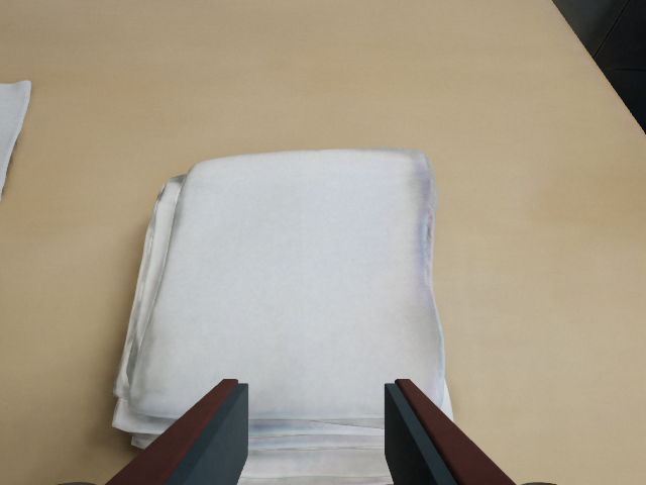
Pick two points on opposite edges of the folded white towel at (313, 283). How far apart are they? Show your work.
Real size ≈ 16.0 cm
Edges: (143, 288), (432, 281)
Size in the image = sqrt((432 - 143)^2 + (288 - 281)^2) = 289 px
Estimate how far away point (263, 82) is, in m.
0.415
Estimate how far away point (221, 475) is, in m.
0.082
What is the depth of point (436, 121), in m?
0.397
